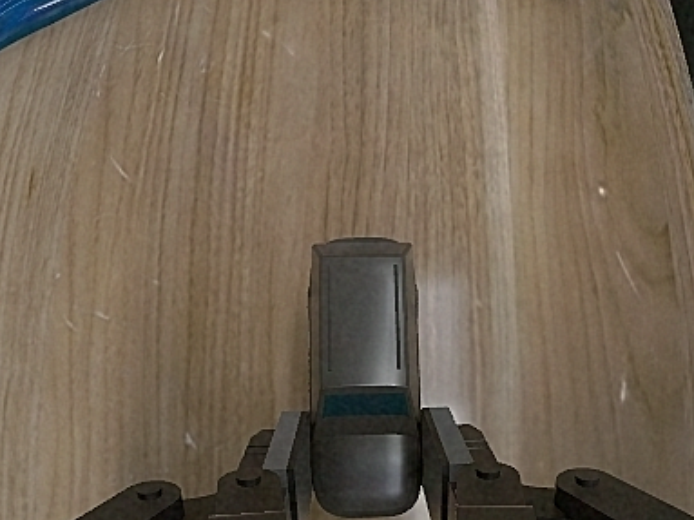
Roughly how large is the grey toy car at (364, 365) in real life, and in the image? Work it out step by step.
Physical size ~ 7.2 cm
Opposite edges: (361, 237), (368, 518)
Apparent size = sqrt((368 - 361)**2 + (518 - 237)**2) = 281 px
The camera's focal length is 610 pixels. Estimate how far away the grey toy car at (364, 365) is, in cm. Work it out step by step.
Distance = focal length * physical size / apparent size = 610 * 7.2 / 281 = 15.6 cm
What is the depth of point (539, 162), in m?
0.267
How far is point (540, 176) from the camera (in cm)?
26.6
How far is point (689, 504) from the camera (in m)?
0.239
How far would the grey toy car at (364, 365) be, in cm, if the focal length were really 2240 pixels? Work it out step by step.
Distance = focal length * physical size / apparent size = 2240 * 7.2 / 281 = 57.4 cm
